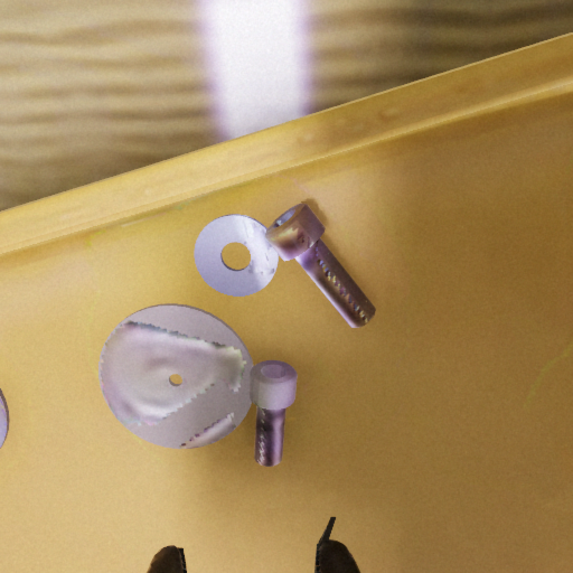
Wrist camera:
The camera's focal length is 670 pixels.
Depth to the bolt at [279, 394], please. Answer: approximately 132 millimeters
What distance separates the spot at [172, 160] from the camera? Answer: approximately 68 millimeters
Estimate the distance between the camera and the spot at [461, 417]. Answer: approximately 140 millimeters
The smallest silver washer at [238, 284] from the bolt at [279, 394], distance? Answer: approximately 23 millimeters
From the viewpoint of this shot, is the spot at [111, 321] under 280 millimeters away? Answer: yes
